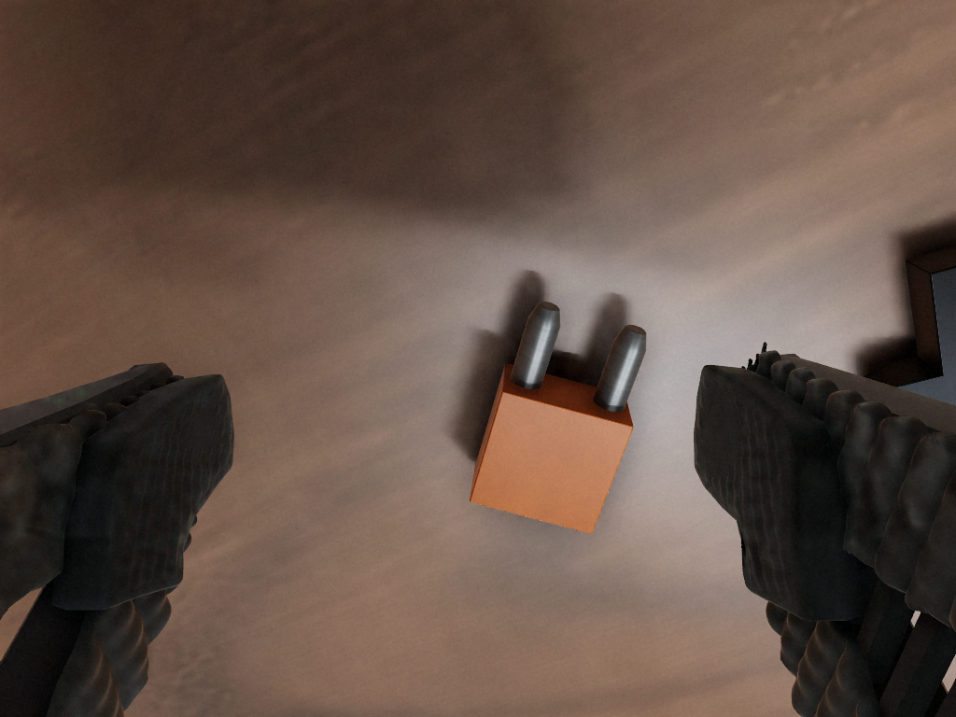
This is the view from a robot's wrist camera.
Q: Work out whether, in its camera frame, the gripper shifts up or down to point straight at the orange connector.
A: Go down to aim at the orange connector.
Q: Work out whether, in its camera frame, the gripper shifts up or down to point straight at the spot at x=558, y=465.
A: Go down to aim at the spot at x=558, y=465.
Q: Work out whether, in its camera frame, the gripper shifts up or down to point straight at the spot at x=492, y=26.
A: Go up to aim at the spot at x=492, y=26.
